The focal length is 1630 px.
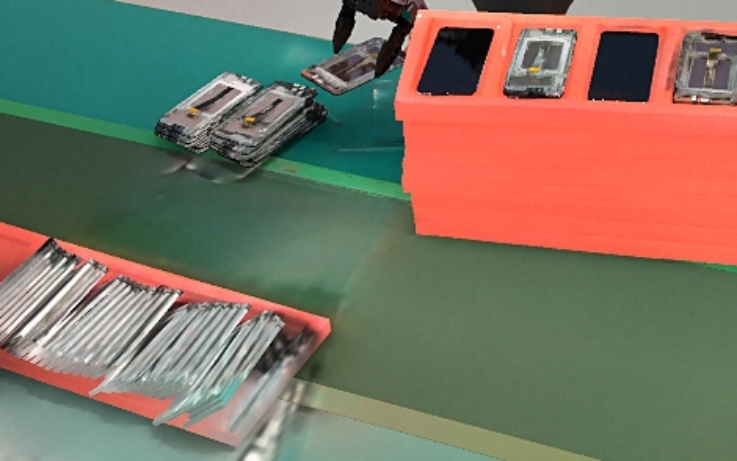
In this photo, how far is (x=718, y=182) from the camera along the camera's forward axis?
1.961 m

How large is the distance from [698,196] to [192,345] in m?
0.637

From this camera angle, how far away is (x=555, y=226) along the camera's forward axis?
205.1 cm

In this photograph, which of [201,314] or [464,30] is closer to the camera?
[201,314]

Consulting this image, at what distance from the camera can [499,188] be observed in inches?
80.32

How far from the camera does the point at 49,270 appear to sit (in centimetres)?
202.5

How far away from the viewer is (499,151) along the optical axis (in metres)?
2.006

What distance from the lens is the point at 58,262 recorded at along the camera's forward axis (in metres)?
2.055

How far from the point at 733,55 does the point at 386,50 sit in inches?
18.86

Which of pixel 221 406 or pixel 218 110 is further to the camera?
pixel 218 110

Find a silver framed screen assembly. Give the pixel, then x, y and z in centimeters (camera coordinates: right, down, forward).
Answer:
(344, 65), at (-3.3, -22.8, 224.9)

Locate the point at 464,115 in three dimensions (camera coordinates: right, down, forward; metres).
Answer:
(0.116, -0.139, 1.964)

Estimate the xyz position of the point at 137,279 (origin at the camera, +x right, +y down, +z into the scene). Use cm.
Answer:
(-29.3, 6.3, 206.8)

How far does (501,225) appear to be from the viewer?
6.789 ft

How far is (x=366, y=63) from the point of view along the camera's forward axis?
225.1 cm

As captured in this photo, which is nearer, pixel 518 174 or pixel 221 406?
pixel 221 406

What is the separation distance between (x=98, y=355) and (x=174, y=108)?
1.734ft

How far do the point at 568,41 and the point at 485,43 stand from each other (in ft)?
0.343
